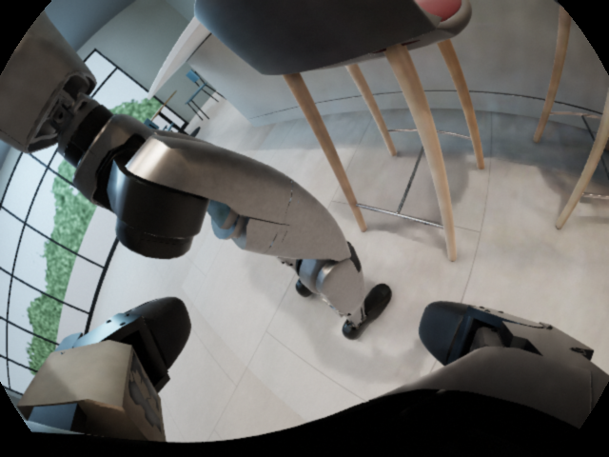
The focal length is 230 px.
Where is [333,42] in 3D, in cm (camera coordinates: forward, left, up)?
(24.0, -3.8, 24.5)

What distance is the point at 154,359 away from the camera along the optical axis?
5.8 cm

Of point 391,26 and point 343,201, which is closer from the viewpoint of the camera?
point 391,26

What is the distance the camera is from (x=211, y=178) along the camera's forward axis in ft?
0.608

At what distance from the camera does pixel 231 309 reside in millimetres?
1028

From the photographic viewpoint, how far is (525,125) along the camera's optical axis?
22.49 inches

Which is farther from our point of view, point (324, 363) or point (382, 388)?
point (324, 363)

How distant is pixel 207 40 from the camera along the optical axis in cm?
101.5

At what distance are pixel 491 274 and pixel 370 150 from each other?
0.714 meters

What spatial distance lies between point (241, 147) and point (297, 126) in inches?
23.76

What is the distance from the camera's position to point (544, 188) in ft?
1.547

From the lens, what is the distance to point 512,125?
0.611 metres

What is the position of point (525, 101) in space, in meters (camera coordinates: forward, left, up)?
(0.526, -0.869, 0.499)

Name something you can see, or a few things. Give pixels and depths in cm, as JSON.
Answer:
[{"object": "chair", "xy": [284, 41], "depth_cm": 25.9}]

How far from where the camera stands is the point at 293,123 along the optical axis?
1503mm

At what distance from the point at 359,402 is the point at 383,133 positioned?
35.39 inches

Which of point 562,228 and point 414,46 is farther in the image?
point 562,228

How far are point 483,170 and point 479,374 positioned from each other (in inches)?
35.57
